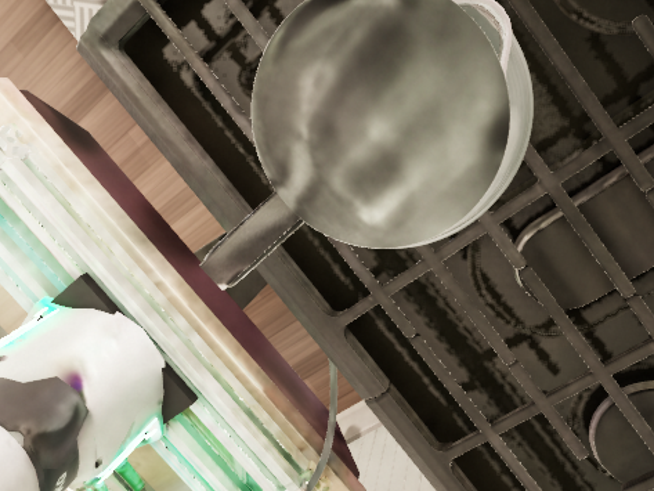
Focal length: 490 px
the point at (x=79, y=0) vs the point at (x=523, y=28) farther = the point at (x=79, y=0)
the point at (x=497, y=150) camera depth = 19 centimetres
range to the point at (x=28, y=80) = 150 centimetres
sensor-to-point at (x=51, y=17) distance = 142 centimetres
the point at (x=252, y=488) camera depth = 59 centimetres
